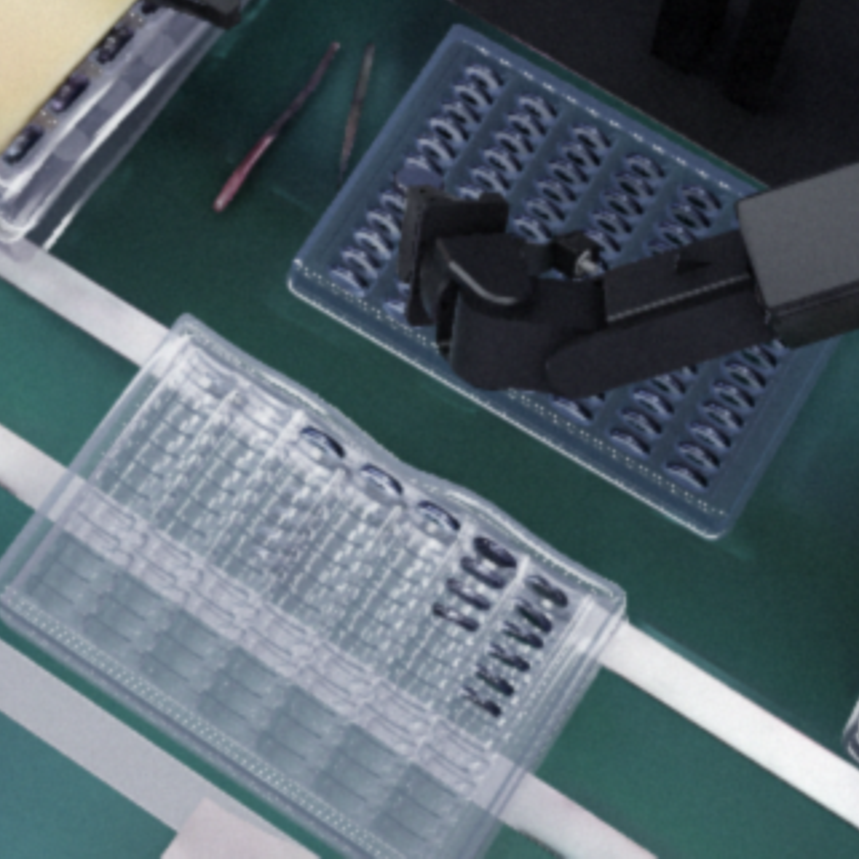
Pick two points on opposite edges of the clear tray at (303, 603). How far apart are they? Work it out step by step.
Real size ≈ 42.2 cm
Endpoints: (77, 456), (535, 754)
Size in the image = √((535 − 77)² + (754 − 456)²) = 546 px
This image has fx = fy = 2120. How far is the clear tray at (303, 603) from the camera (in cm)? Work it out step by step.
Distance from the camera = focal length × real size / size in the image = 2120 × 42.2 / 546 = 163.9 cm
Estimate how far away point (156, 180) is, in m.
1.834
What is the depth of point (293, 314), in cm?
179.4
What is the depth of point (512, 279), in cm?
142.6
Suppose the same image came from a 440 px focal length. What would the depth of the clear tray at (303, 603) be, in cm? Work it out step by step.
Distance from the camera = focal length × real size / size in the image = 440 × 42.2 / 546 = 34.0 cm
